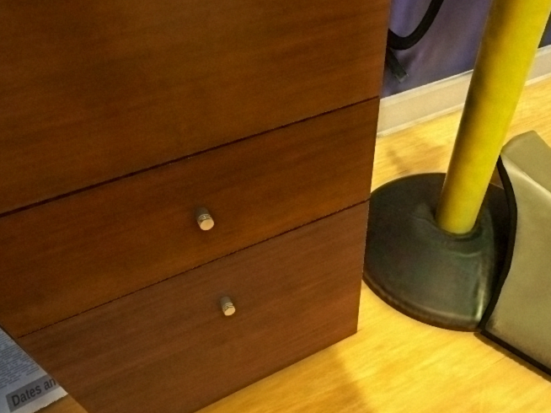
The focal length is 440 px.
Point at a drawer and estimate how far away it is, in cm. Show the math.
Pixel: (217, 351)
Opposite edges: (68, 393), (362, 276)
Span in pixels = √((362 − 68)² + (393 − 276)²) = 316 px
Physical span ≈ 34.8 cm
Distance = focal length × physical span / span in pixels = 440 × 34.8 / 316 = 48.5 cm
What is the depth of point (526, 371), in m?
0.609
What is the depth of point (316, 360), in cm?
63.0
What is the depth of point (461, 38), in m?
0.944
